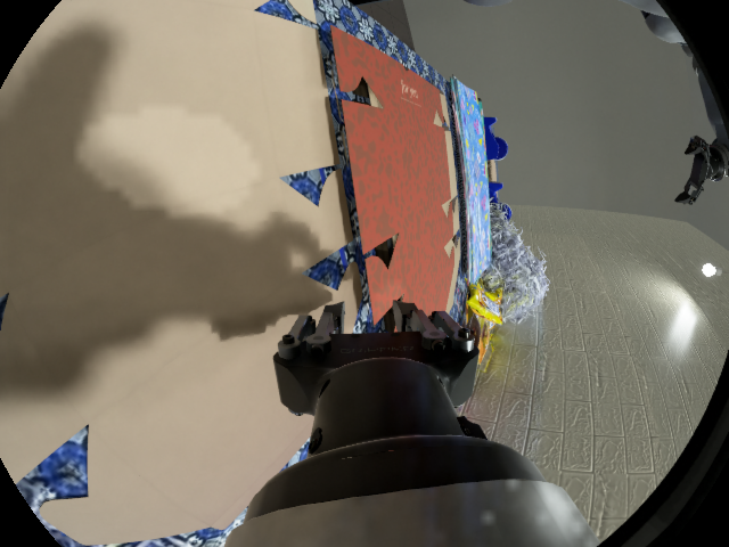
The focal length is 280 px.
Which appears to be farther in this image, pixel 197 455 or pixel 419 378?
pixel 197 455

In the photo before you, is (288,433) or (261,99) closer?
(261,99)

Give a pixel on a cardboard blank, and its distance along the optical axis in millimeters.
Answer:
(455,185), 520 millimeters

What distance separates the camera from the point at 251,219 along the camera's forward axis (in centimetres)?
16.2

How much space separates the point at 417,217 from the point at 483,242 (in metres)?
0.49

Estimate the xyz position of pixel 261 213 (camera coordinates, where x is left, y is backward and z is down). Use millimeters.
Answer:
(66, -168, -38)

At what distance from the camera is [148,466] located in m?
0.10

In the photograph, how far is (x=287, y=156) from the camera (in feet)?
0.59

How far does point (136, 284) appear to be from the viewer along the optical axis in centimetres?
10.3

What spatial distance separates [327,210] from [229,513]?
260 mm

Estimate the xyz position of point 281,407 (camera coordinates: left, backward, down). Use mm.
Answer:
(64, -194, 103)

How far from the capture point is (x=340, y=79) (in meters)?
0.19

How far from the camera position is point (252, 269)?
0.17 metres

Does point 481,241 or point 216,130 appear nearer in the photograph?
point 216,130

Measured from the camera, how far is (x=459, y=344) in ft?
0.38

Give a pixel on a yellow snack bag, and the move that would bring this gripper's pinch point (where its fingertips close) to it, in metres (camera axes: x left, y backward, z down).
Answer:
(476, 304), offset (-0.299, -0.480, 0.060)

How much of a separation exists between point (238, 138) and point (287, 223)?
0.224ft

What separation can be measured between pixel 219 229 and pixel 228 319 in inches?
2.09

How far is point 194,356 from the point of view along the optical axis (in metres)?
0.13
